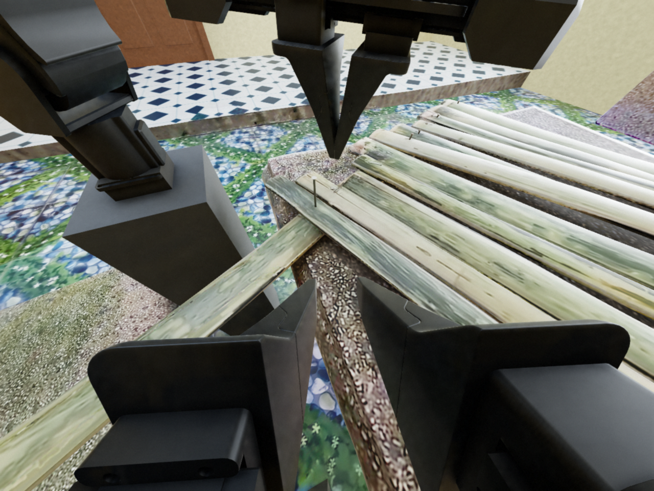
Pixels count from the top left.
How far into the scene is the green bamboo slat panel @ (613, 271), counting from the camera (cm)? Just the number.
15.4
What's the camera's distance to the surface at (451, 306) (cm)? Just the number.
13.5
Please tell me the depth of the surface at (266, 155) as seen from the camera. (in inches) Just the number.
55.0
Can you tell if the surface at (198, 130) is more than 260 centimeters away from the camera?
no
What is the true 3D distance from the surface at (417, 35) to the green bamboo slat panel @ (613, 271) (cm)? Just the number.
22.0
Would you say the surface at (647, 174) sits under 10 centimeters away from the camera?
no
